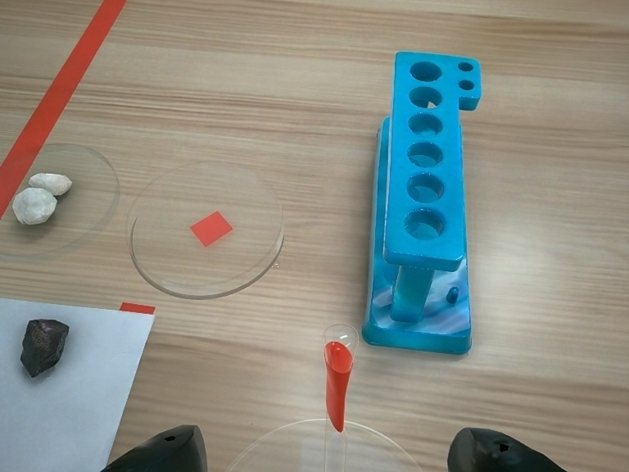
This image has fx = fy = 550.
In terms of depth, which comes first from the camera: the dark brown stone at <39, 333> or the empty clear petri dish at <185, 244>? dark brown stone
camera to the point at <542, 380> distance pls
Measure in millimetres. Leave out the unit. 288
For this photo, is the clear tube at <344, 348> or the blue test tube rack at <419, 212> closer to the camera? clear tube
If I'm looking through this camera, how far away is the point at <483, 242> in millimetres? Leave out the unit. 339
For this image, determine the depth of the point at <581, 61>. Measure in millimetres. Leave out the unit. 442
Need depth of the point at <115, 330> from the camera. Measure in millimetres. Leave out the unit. 301
